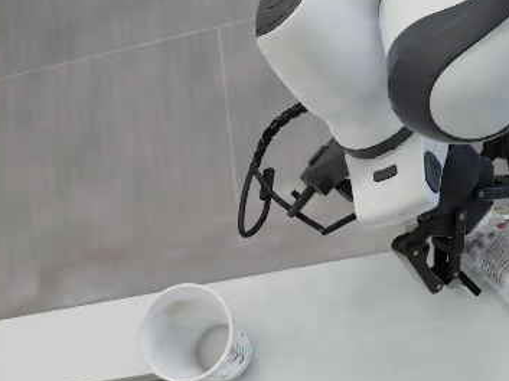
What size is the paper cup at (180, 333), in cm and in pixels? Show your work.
Actual span: about 9.5 cm
Opposite edges: (138, 338), (240, 327)
Span in the image = sqrt((240 - 138)^2 + (338 - 327)^2) = 103 px
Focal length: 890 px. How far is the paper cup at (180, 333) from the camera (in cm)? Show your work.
Depth = focal length * actual span / span in the image = 890 * 9.5 / 103 = 82.1 cm
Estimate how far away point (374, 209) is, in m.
0.673
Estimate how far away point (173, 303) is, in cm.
83.6
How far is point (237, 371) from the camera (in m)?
0.875
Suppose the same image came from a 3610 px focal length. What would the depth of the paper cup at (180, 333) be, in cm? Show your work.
Depth = focal length * actual span / span in the image = 3610 * 9.5 / 103 = 333.0 cm
